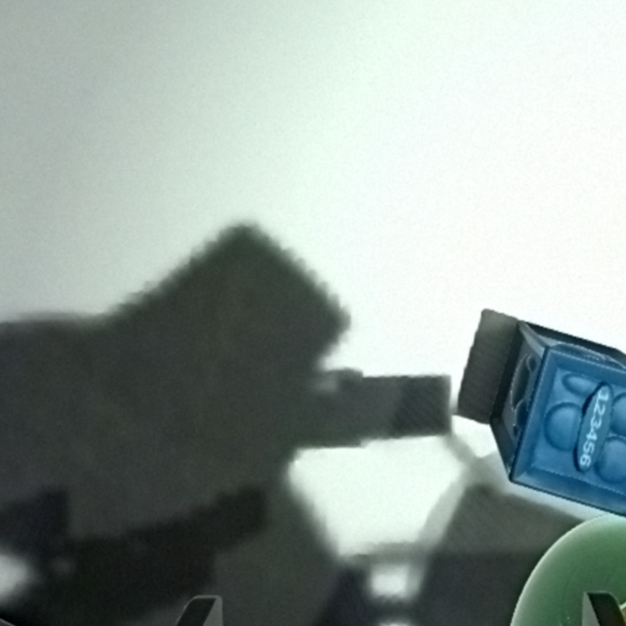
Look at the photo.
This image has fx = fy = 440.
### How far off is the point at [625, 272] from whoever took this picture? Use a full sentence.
As far as I can tell, the point at [625, 272] is 190 mm from the camera.

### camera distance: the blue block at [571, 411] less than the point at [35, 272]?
Yes

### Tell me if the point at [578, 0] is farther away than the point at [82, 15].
No

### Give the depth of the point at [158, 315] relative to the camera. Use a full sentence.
Relative to the camera, the point at [158, 315] sits at a depth of 256 mm.

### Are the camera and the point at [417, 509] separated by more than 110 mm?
Yes

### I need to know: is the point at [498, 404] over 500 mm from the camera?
No

